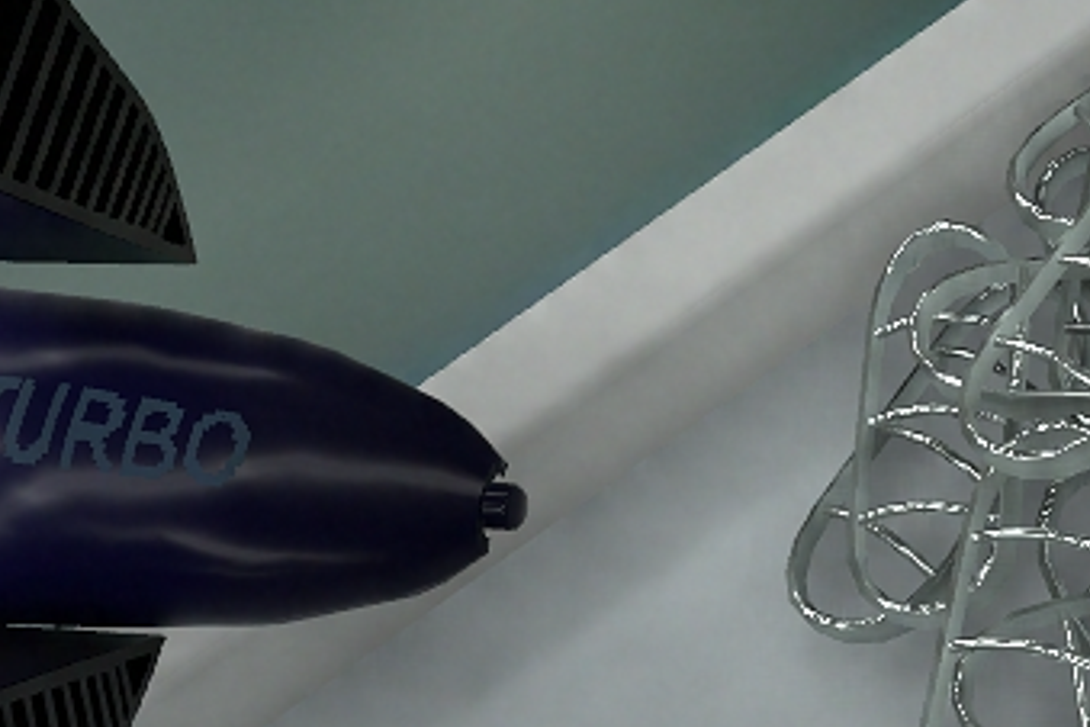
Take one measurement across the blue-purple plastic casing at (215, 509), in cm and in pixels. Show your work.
Actual size ≈ 3.3 cm
Edge pixels: (215, 318), (215, 626)
Size in pixels = 626 - 318 = 308 px
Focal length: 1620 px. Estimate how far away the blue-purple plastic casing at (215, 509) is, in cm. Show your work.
Depth = focal length × actual size / size in pixels = 1620 × 3.3 / 308 = 17.4 cm
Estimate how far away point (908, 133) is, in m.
0.214
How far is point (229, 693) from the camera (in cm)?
21.7
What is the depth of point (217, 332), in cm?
17.5
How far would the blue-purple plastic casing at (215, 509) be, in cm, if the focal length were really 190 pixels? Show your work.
Depth = focal length × actual size / size in pixels = 190 × 3.3 / 308 = 2.0 cm
